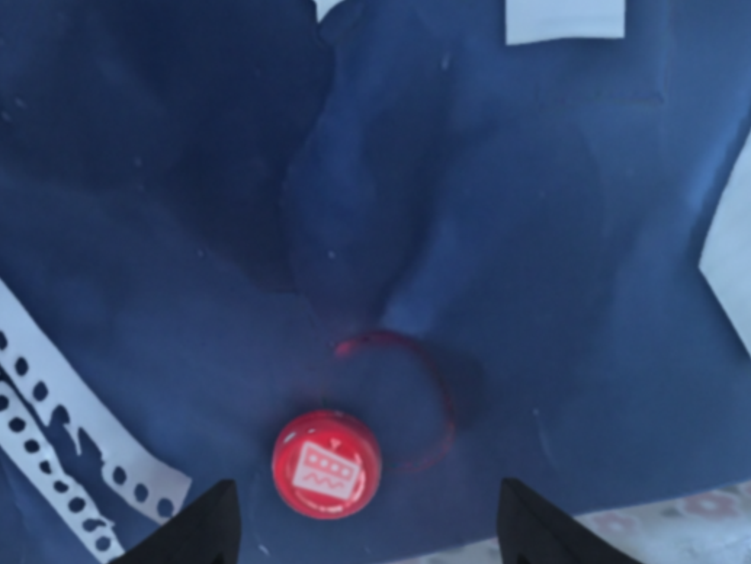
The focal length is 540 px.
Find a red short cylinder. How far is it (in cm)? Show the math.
Location: (314, 473)
Edges: (273, 464), (382, 464)
Size in pixels = 382 - 273 = 109 px
Real size ~ 3.5 cm
Distance from the camera = focal length * real size / size in pixels = 540 * 3.5 / 109 = 17.3 cm
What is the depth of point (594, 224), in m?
0.158
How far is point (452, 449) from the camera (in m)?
0.189
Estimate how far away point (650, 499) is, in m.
0.205
